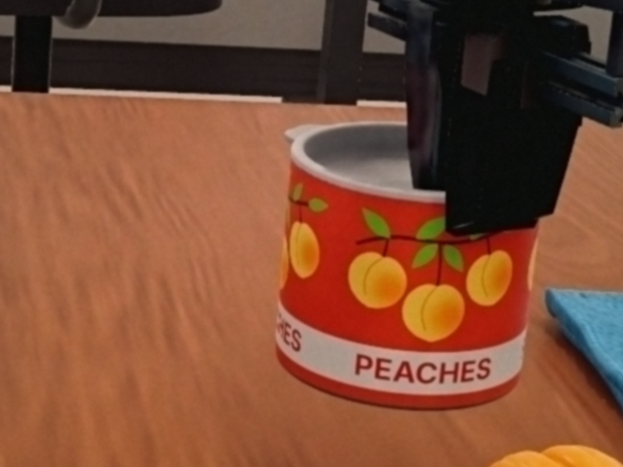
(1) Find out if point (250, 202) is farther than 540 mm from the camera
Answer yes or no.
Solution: yes
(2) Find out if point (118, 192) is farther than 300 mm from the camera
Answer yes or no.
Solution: yes
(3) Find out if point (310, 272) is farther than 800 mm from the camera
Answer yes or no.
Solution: no
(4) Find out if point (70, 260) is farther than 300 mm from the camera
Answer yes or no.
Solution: yes
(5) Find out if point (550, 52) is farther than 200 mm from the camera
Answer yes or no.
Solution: yes
